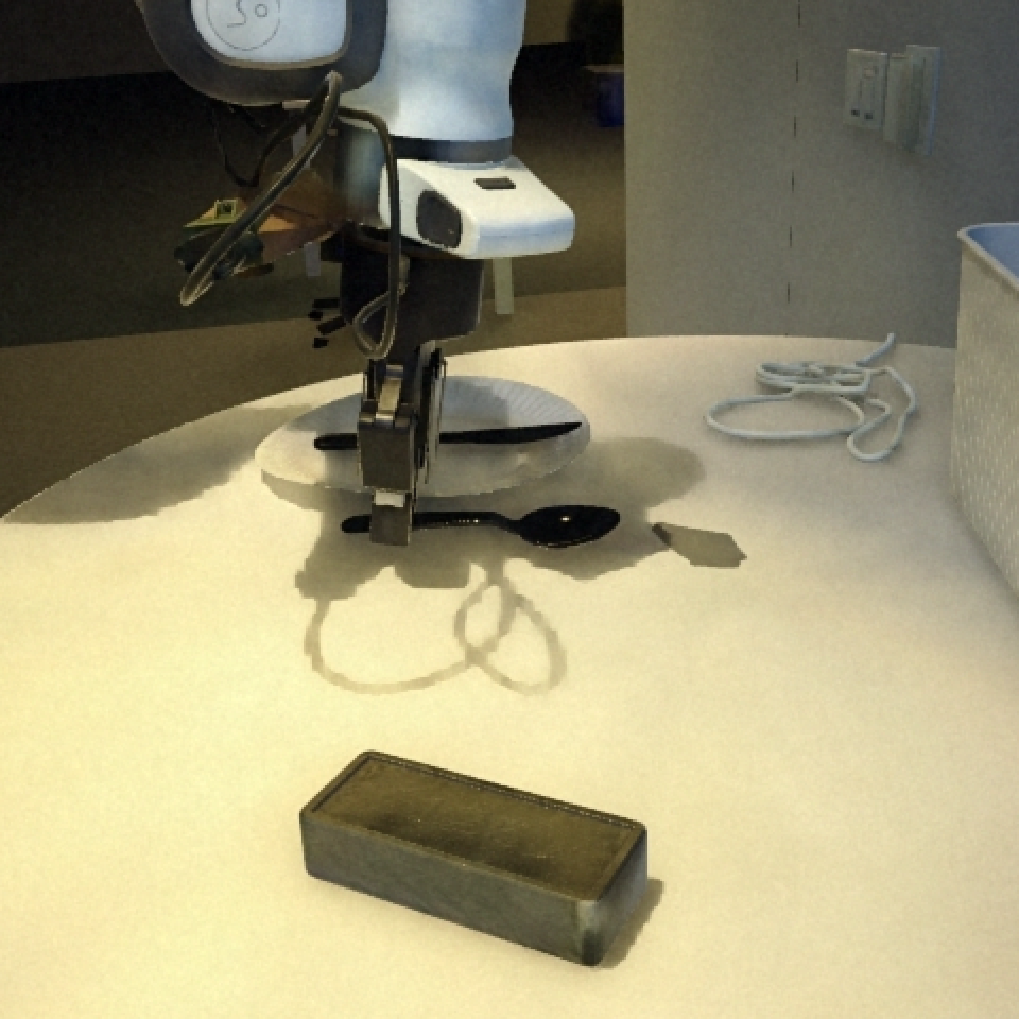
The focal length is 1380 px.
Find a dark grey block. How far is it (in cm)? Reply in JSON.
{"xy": [366, 824], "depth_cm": 51.7}
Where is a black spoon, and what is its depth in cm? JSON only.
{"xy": [589, 525], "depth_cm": 77.6}
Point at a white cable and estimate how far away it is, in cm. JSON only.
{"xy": [809, 383], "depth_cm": 101.8}
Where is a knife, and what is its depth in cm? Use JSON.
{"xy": [565, 427], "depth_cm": 92.7}
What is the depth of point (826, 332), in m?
2.29
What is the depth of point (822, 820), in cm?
55.0
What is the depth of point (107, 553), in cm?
81.7
